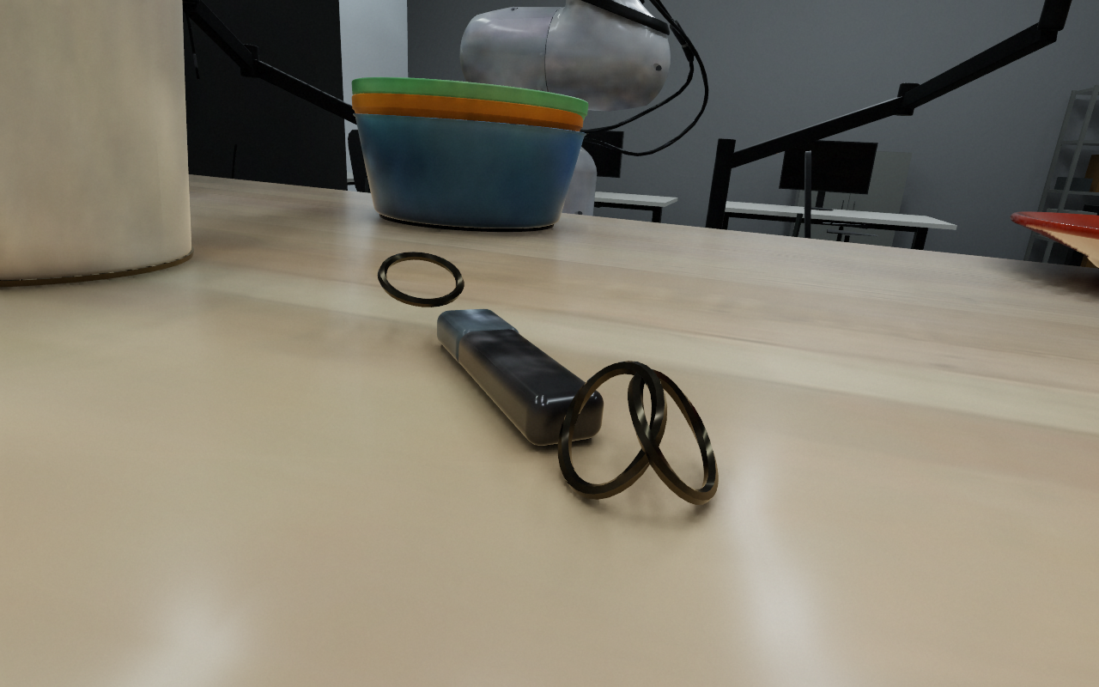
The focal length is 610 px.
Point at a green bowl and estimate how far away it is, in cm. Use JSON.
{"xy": [443, 89], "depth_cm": 25.9}
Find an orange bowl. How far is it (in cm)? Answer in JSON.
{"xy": [443, 103], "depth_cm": 26.1}
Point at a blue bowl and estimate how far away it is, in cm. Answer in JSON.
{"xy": [418, 186], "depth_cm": 28.0}
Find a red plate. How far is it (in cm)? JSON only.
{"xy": [1074, 234], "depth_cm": 25.0}
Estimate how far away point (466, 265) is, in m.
0.209
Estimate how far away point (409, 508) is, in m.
0.069
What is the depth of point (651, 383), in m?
0.071
